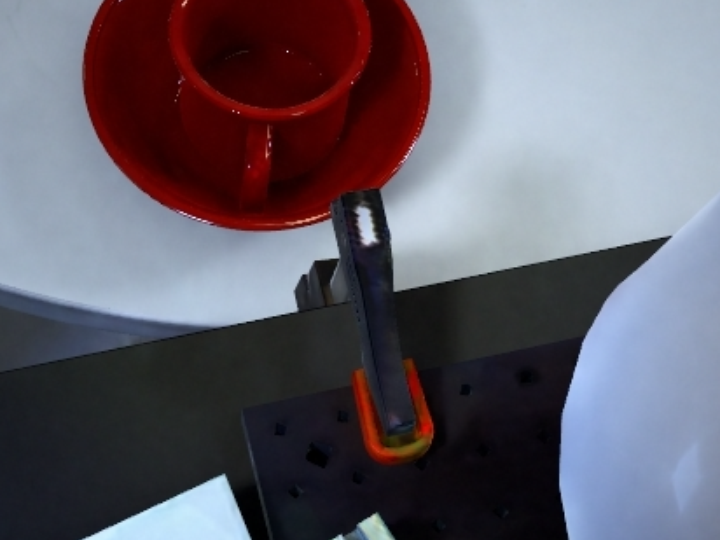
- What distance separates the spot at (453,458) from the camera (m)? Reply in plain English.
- The spot at (453,458) sits about 0.709 m away.
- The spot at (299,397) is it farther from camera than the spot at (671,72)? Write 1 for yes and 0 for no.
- 0
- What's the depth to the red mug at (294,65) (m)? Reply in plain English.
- About 0.905 m.
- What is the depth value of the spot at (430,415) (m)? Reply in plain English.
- The camera is 0.715 m from the spot at (430,415).
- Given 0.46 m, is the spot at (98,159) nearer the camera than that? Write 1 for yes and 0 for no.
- 0
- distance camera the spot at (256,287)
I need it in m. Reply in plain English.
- Roughly 0.865 m.
